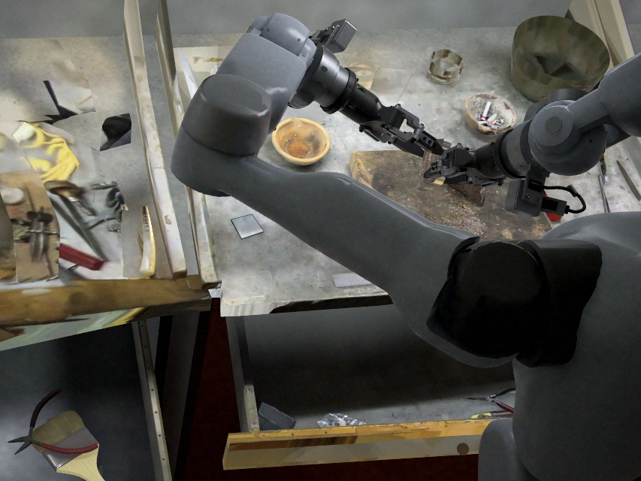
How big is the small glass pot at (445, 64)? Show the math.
Actual span ≈ 6.2 cm
Edge pixels: (429, 62), (461, 73)
Apparent span = sqrt((461 - 429)^2 + (73 - 62)^2) = 34 px
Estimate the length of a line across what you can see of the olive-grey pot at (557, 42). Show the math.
Actual span ≈ 18.3 cm
Edge pixels: (511, 64), (605, 45)
Apparent span = sqrt((605 - 511)^2 + (64 - 45)^2) = 96 px
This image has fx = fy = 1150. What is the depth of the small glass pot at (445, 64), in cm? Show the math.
Distance from the camera = focal length * actual span / apparent span = 1150 * 6.2 / 34 = 209.7 cm
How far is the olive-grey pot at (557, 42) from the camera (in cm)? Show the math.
Distance from the camera = focal length * actual span / apparent span = 1150 * 18.3 / 96 = 219.2 cm
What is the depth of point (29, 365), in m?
1.843
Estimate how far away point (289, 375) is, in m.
1.907
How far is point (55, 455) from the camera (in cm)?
173.5
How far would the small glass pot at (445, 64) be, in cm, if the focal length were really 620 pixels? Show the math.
Distance from the camera = focal length * actual span / apparent span = 620 * 6.2 / 34 = 113.1 cm
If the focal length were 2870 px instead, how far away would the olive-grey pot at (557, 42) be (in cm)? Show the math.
Distance from the camera = focal length * actual span / apparent span = 2870 * 18.3 / 96 = 547.1 cm
